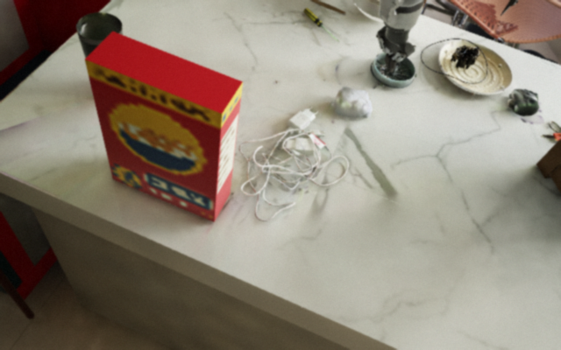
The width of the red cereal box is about twenty-four centimetres.
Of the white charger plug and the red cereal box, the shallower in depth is the red cereal box.
